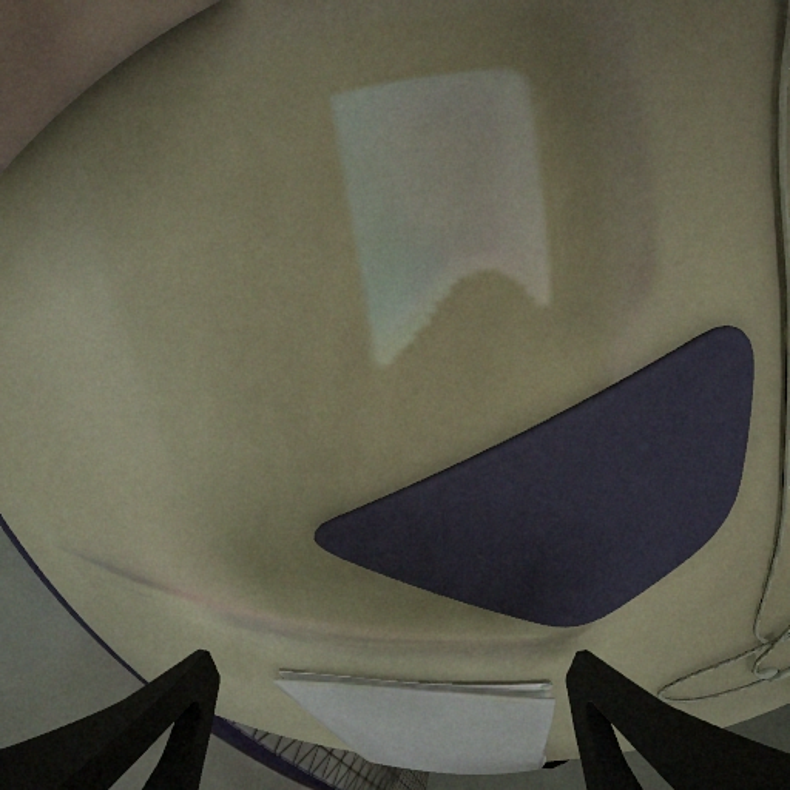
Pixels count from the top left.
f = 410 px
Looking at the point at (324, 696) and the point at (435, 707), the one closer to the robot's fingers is the point at (435, 707).
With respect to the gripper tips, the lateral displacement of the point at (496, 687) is 5.5 centimetres to the right.
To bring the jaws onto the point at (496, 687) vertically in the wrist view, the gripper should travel 10.2 centimetres down.
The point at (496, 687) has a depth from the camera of 17.7 centimetres.
